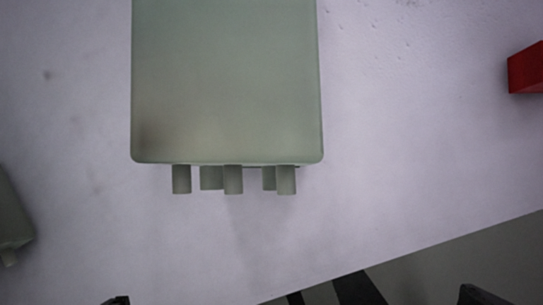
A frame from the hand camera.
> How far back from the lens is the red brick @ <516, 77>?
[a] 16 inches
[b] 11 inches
b
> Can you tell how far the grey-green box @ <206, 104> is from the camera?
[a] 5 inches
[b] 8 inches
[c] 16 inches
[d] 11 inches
a
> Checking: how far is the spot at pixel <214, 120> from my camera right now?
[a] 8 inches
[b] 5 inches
b
